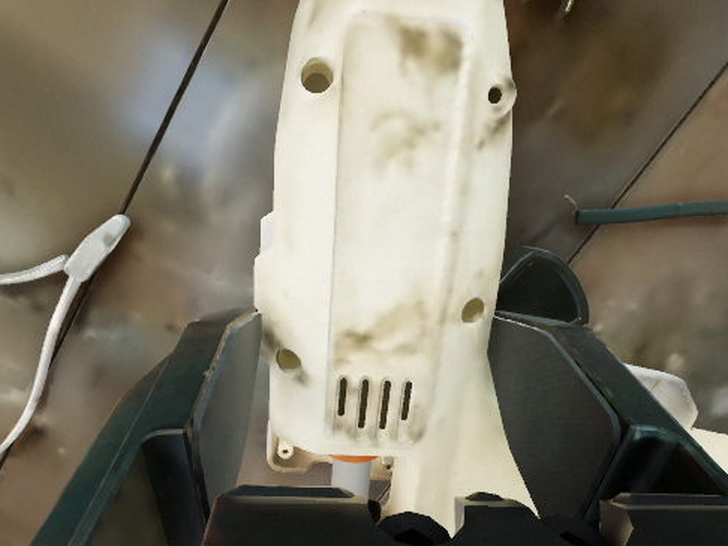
Before approaching the blue-grey cord at pixel column 721, row 210, the arm must first move 4.9 inches to the right and 0.3 inches up.
The gripper's remaining advance to be level with the blue-grey cord at pixel column 721, row 210 is 2.5 inches.
